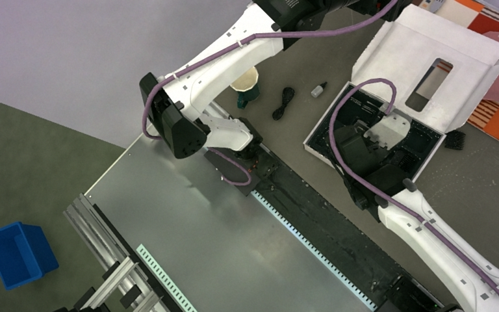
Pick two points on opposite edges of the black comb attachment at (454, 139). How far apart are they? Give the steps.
Actual span: about 5.1 cm
Endpoints: (453, 149), (457, 130)
Span in the image = sqrt((457 - 453)^2 + (149 - 130)^2) = 19 px
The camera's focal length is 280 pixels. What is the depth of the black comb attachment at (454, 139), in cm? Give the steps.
Depth = focal length * actual span / span in the image = 280 * 5.1 / 19 = 75.2 cm
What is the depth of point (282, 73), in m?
0.862
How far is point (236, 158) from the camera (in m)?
0.818
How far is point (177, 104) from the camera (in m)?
0.383
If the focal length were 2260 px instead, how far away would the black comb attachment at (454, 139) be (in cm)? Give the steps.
Depth = focal length * actual span / span in the image = 2260 * 5.1 / 19 = 606.6 cm
